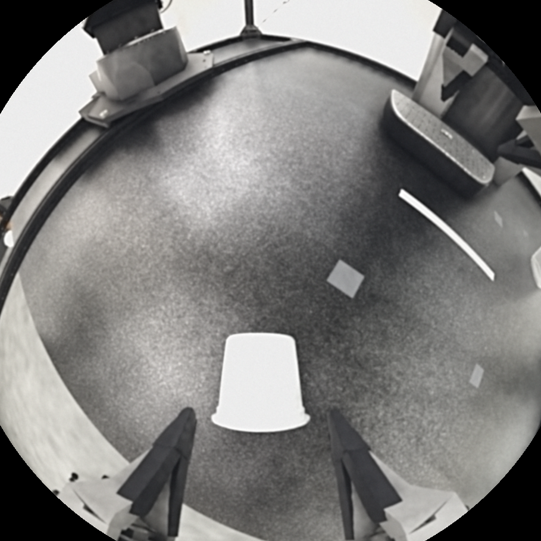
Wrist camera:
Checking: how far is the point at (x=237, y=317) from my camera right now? Roughly 0.136 metres
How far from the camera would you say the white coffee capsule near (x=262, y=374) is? Roughly 0.088 metres
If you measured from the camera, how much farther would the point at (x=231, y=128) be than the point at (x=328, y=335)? Roughly 0.062 metres
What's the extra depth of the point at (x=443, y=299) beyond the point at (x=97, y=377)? Roughly 0.022 metres
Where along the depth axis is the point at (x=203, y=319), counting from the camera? Roughly 0.135 metres
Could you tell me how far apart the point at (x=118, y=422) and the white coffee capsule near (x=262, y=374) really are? Roughly 0.136 metres
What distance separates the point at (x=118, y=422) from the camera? Roughly 0.108 metres
